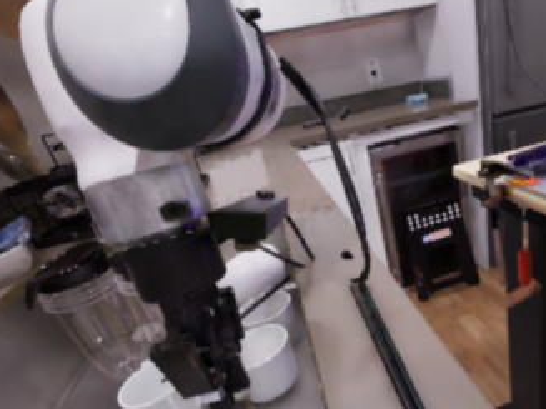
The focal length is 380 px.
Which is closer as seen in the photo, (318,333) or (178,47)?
(178,47)

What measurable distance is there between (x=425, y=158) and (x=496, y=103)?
394 mm

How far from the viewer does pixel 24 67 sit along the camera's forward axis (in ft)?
4.170

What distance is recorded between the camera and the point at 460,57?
1.732 metres

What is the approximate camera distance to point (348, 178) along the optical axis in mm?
307

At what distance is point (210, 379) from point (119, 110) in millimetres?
214

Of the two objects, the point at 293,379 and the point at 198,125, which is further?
the point at 293,379

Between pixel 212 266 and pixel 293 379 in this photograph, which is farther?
pixel 293 379

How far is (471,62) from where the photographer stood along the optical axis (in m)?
1.637

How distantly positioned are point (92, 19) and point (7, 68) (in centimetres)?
113.4

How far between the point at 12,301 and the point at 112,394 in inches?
7.56

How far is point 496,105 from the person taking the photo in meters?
1.582

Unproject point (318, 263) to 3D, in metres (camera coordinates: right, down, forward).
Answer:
(0.059, 0.071, 0.438)

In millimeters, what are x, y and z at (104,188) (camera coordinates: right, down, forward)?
(-114, -7, 325)

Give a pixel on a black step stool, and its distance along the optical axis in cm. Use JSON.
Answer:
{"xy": [430, 230], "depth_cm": 175.9}

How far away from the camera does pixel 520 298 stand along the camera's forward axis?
0.645 metres

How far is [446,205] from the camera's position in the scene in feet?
5.731

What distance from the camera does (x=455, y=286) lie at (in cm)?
182.0

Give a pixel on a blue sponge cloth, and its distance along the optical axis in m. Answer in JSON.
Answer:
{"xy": [22, 231], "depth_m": 0.700}
